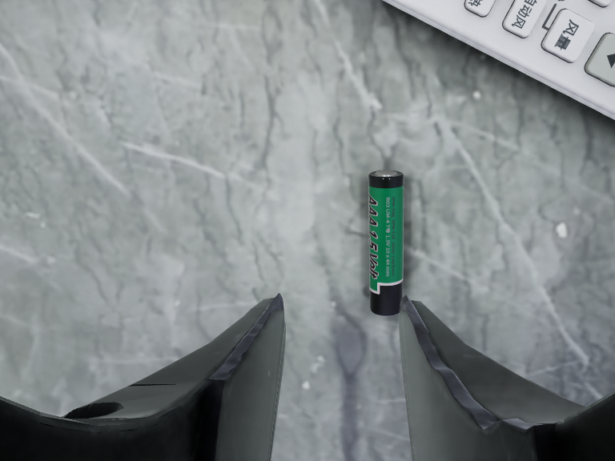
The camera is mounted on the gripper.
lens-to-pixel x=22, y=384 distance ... 20.8 cm.
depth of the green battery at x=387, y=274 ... 16.8 cm.
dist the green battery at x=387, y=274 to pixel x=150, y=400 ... 10.2 cm.
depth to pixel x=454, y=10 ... 13.6 cm.
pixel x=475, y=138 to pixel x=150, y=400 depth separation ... 8.6 cm.
